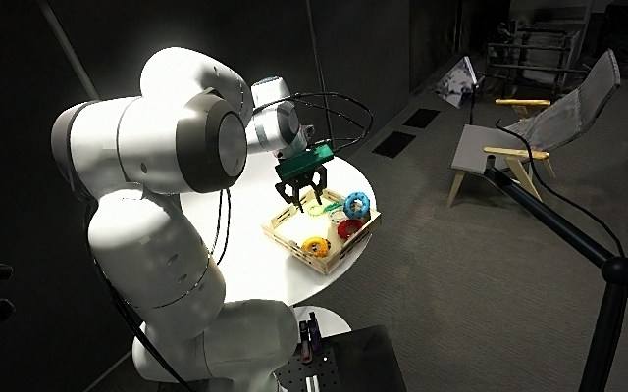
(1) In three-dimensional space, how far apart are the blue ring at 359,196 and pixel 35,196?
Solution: That's roughly 1.40 m.
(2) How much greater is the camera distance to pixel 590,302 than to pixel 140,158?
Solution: Looks like 1.69 m.
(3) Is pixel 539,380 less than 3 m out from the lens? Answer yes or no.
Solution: yes
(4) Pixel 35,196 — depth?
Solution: The camera is 1.64 m from pixel 35,196.
